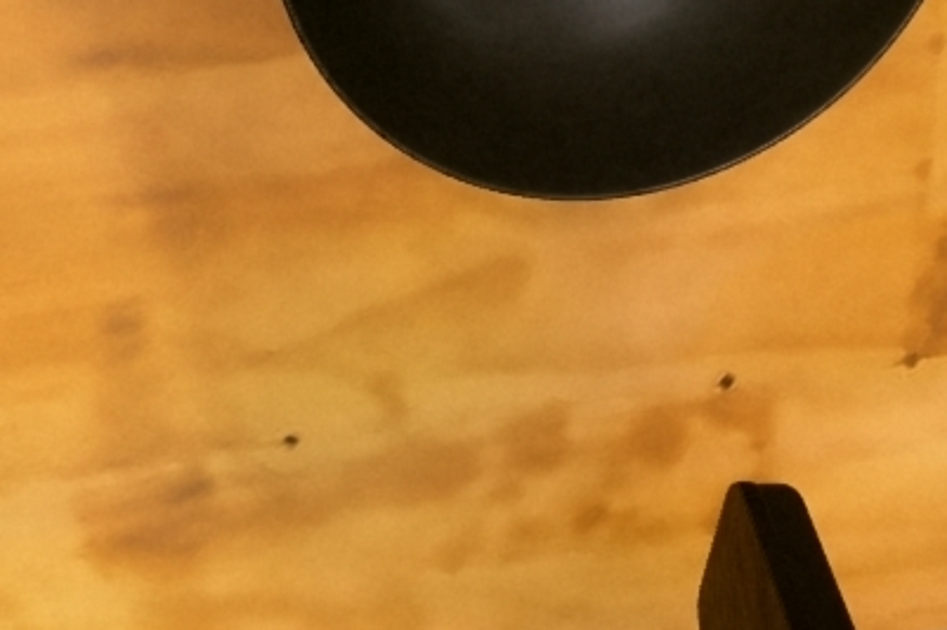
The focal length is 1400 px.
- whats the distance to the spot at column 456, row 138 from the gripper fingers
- The gap between the jaw tips and the spot at column 456, row 138 is about 248 mm.
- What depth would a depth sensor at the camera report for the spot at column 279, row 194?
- Along the camera's viewing axis, the spot at column 279, row 194 is 460 mm out.
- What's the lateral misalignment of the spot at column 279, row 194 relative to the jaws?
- Laterally, the spot at column 279, row 194 lies away from the gripper tips by 4 mm left.
